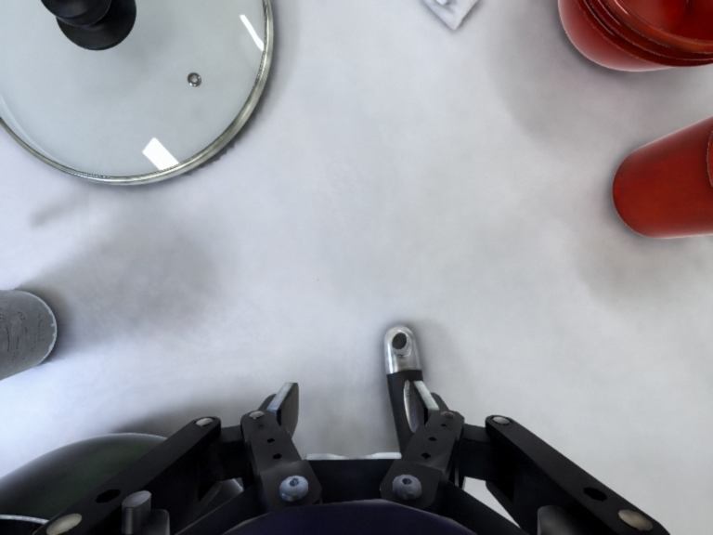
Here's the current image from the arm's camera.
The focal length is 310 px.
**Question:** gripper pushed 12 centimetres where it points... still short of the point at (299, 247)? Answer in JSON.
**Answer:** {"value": false}

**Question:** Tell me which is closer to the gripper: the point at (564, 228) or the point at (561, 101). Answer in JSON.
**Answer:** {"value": "point at (564, 228)"}

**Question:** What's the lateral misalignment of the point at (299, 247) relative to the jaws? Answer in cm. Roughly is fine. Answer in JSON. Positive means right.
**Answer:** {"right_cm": -5}

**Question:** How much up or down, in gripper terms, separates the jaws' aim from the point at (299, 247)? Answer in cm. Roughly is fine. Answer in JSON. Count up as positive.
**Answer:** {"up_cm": 9}

